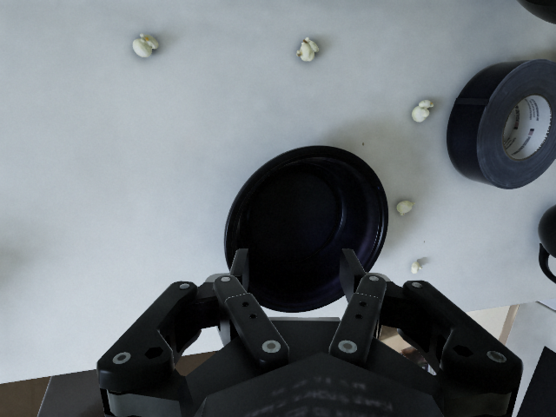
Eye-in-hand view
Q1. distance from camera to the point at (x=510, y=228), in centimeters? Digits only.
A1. 53.6

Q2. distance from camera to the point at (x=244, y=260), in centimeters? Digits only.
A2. 19.1

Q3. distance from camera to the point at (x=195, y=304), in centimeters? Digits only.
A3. 15.6

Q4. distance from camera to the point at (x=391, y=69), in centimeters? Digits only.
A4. 38.4

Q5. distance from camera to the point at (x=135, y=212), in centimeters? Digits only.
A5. 34.0

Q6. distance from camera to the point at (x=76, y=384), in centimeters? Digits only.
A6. 51.7

